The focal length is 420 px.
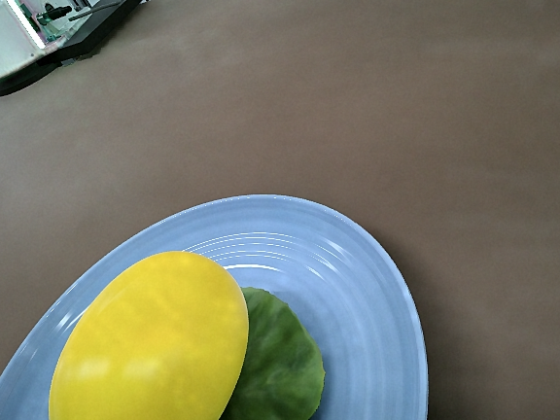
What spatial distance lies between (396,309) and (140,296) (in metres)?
0.096

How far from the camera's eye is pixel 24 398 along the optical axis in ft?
0.687

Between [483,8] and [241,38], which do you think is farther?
[241,38]

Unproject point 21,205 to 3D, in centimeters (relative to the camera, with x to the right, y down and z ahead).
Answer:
(-23.3, -0.4, 39.4)

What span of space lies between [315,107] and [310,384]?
0.219m

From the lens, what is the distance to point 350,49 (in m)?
0.376

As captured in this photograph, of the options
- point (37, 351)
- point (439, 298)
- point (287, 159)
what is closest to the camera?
point (439, 298)

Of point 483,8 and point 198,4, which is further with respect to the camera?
point 198,4

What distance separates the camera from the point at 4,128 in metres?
0.567

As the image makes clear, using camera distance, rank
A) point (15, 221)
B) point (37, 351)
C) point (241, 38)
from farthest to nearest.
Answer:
1. point (241, 38)
2. point (15, 221)
3. point (37, 351)

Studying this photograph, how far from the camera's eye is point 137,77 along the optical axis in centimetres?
52.3

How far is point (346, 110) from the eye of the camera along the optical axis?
1.020 ft

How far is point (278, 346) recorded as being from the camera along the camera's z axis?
188 millimetres

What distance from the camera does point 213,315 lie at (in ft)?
0.502

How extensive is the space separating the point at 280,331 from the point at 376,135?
14.8 centimetres

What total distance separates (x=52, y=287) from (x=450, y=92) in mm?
298

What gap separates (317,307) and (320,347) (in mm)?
20

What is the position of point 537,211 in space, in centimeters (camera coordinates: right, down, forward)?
(12.2, 0.1, 19.5)

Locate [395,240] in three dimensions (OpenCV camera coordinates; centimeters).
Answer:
(5.9, 1.6, 21.4)

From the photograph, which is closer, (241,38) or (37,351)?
(37,351)

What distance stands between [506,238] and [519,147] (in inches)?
2.54

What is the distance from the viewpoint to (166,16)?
2.206 ft

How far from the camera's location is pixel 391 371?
0.514 feet
